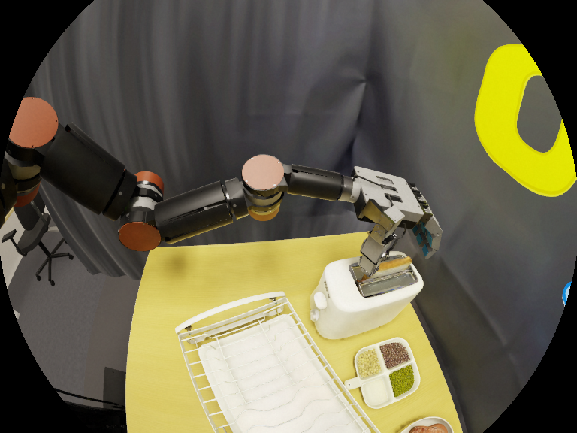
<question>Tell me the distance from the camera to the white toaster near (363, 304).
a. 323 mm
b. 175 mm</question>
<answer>a</answer>
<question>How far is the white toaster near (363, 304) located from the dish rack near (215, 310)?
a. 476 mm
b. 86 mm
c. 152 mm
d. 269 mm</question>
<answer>d</answer>
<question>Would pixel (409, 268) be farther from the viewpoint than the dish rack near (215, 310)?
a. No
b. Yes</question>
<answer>b</answer>
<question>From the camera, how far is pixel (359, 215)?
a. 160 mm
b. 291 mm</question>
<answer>b</answer>
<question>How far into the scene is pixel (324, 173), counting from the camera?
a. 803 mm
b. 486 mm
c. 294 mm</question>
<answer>c</answer>
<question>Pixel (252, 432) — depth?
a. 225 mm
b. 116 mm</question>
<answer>a</answer>
